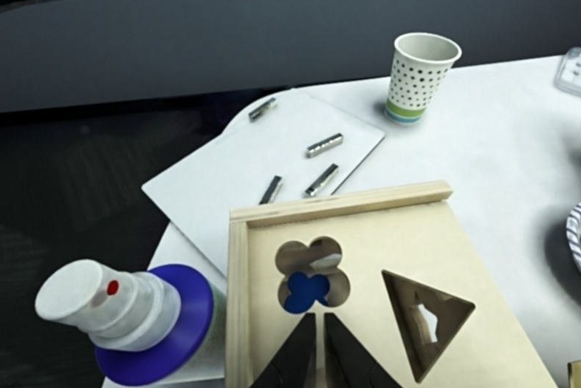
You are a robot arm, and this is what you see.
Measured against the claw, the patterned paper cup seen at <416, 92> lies right.
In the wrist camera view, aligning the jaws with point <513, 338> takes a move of 93 millimetres to the right and 17 millimetres down.
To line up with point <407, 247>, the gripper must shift right.
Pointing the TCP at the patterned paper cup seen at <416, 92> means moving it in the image up.
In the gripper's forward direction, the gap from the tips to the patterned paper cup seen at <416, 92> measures 264 millimetres.
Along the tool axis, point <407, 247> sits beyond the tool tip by 44 millimetres.
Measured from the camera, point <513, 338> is 115 millimetres away.
